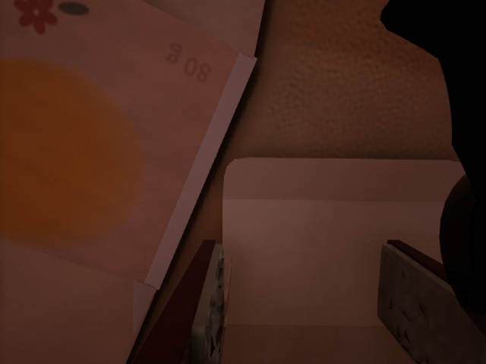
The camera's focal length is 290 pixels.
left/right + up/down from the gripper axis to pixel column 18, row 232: Left by 87 mm, up by 11 mm
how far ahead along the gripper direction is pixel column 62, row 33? Roughly 6 mm
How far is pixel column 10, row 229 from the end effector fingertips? Roughly 91 mm
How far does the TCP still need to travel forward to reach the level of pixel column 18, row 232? Roughly 9 mm
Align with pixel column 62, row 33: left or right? Left
